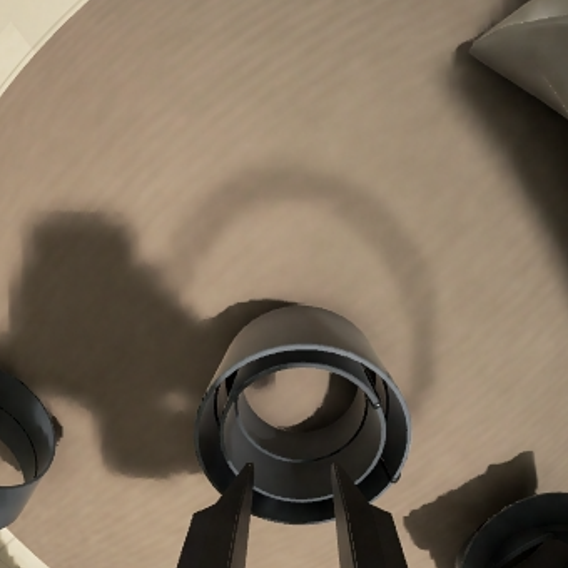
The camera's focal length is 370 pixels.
Query: How far off is the point at (x=326, y=39) from whoever took this picture (centimetres)? Just the number.
Result: 17.1
Query: Identify whichever of the point at (x=224, y=500) and the point at (x=368, y=114) lies farther from the camera.
Result: point at (x=368, y=114)
Query: Work out how far the point at (x=306, y=293) is from the camera's viewpoint. Give it in centimetres. Just the number.
Result: 19.3
